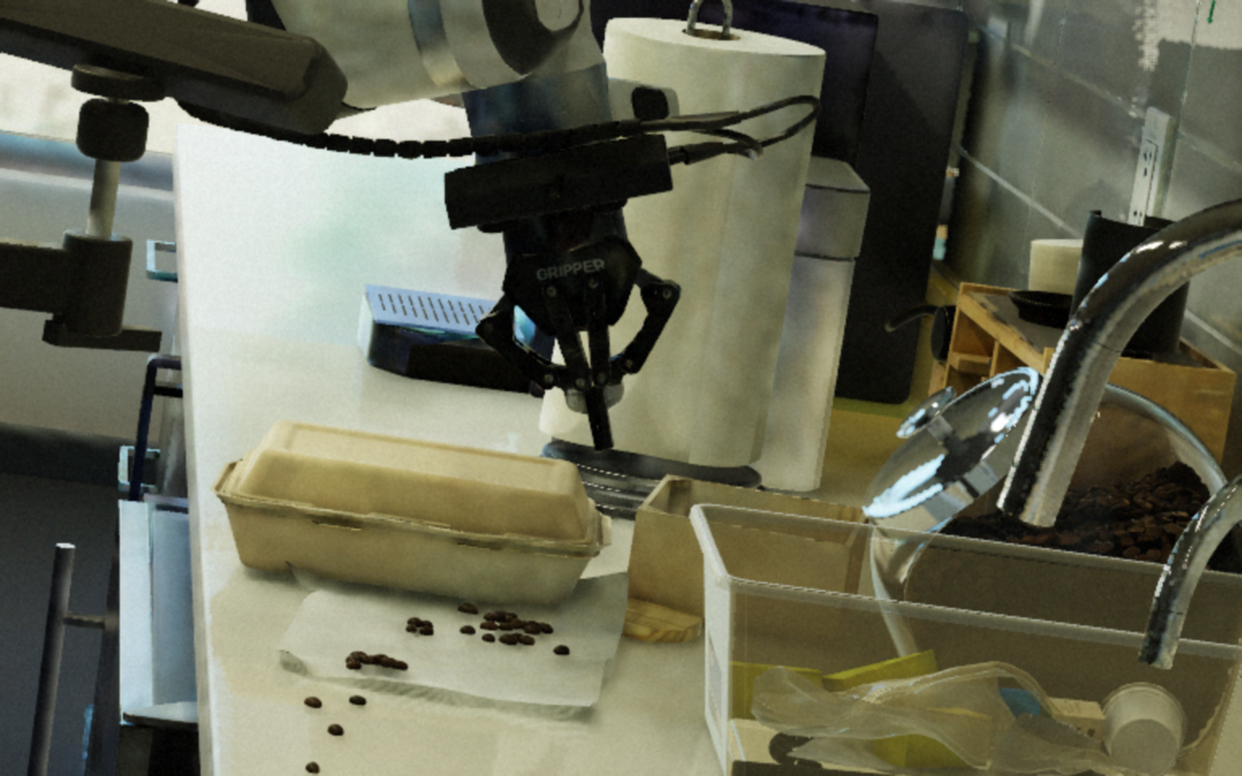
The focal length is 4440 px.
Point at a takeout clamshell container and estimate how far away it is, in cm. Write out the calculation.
Position in the image: (364, 508)
Edge pixels: (212, 486), (611, 541)
Size in the image = sqrt((611 - 212)^2 + (541 - 486)^2) = 403 px
Physical size: about 24.0 cm
Depth = focal length * physical size / size in the image = 4440 * 24.0 / 403 = 264.4 cm
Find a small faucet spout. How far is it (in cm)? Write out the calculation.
Position in the image: (1221, 511)
Edge pixels: (1145, 664), (1233, 478)
Size in the image = sqrt((1233 - 1145)^2 + (664 - 478)^2) = 206 px
Physical size: about 9.8 cm
Depth = focal length * physical size / size in the image = 4440 * 9.8 / 206 = 211.2 cm
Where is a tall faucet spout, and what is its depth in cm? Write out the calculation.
Position in the image: (1042, 469)
Edge pixels: (1001, 509), (1213, 205)
Size in the image = sqrt((1213 - 1001)^2 + (509 - 205)^2) = 371 px
Physical size: about 16.2 cm
Depth = focal length * physical size / size in the image = 4440 * 16.2 / 371 = 193.9 cm
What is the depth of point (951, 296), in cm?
351.0
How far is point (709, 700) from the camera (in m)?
2.379
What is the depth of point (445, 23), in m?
2.501
